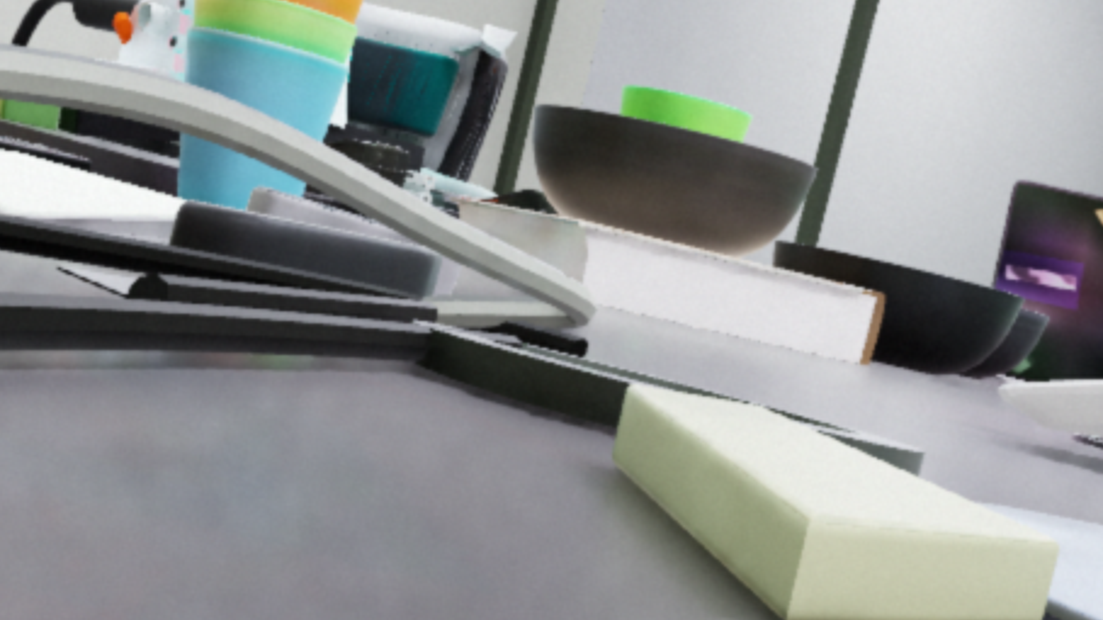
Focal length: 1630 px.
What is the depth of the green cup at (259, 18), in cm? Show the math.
Real span: about 7.5 cm
Edges: (194, 1), (351, 42)
Apparent span = sqrt((351 - 194)^2 + (42 - 1)^2) = 162 px
Distance = focal length * real span / apparent span = 1630 * 7.5 / 162 = 75.5 cm
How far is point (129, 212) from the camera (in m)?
0.377
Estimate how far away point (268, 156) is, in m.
0.243
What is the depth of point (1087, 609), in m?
0.145
